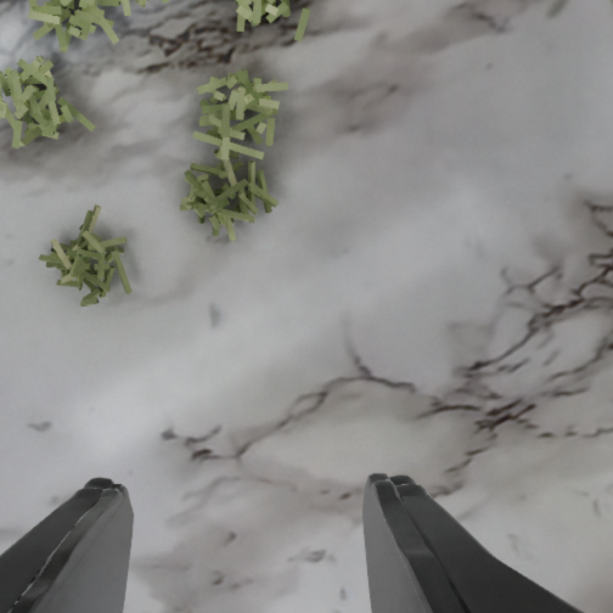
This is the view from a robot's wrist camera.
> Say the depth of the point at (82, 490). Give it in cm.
13.5
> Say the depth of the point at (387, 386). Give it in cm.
23.5
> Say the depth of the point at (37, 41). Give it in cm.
20.4
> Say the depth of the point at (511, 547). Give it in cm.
25.3
